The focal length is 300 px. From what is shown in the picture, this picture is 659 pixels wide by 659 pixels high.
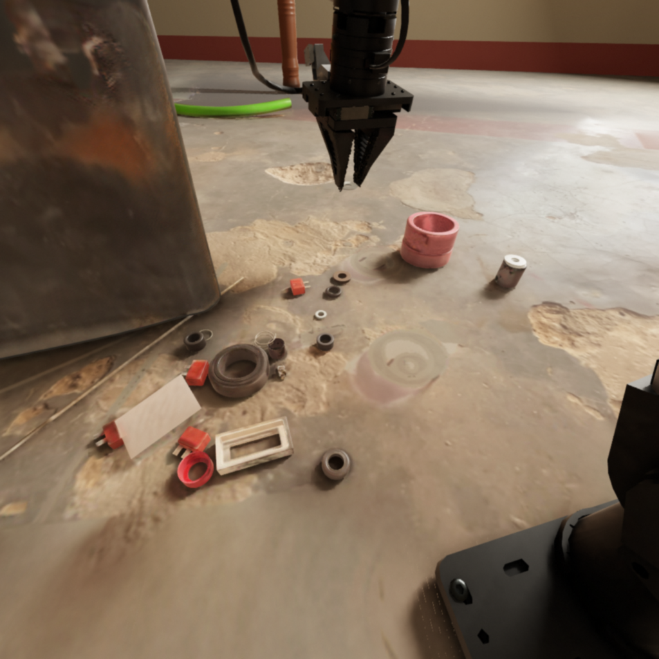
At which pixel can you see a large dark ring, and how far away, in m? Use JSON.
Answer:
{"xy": [257, 378], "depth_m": 0.274}

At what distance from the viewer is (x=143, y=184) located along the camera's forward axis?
0.795ft

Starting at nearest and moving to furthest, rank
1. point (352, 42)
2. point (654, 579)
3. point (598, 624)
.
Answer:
point (654, 579), point (598, 624), point (352, 42)

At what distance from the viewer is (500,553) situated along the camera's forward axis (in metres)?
0.179

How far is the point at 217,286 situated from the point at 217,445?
7.46 inches

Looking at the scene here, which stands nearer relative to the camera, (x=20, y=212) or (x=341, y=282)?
(x=20, y=212)

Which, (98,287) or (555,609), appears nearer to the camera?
(555,609)

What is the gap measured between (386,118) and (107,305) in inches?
13.28

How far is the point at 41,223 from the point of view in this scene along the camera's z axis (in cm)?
23.5

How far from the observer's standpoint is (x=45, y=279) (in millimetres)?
262

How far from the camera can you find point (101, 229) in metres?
0.252

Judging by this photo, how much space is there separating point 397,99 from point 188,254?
0.846 feet

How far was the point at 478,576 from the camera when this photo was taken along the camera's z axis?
172 millimetres

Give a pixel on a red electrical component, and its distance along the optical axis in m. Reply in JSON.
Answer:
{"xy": [196, 439], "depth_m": 0.237}

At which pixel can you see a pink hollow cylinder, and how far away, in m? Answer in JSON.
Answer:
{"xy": [440, 260], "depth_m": 0.415}

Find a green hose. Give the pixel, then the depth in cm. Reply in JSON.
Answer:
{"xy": [200, 113], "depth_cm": 108.0}

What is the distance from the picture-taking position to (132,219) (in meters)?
0.257

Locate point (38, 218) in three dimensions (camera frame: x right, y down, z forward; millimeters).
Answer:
(-224, -85, 232)

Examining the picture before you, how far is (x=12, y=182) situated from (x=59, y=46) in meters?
0.097

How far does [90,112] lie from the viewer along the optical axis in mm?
204

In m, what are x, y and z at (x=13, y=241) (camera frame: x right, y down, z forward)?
(-0.248, -0.069, 0.237)
